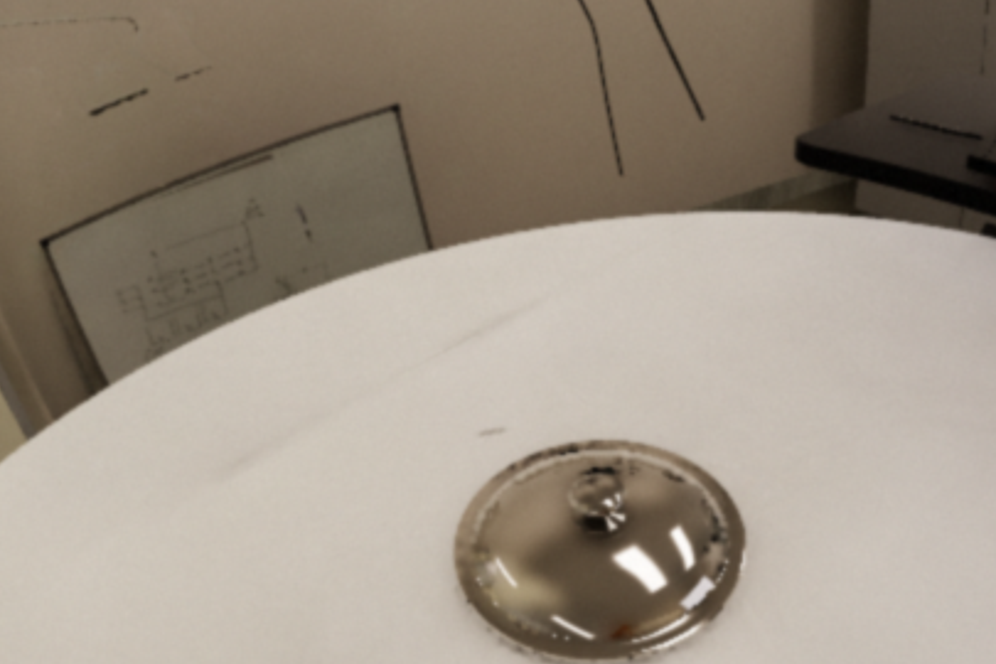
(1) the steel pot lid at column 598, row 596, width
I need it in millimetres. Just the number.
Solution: 95
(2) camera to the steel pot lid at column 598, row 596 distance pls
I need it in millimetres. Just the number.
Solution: 181
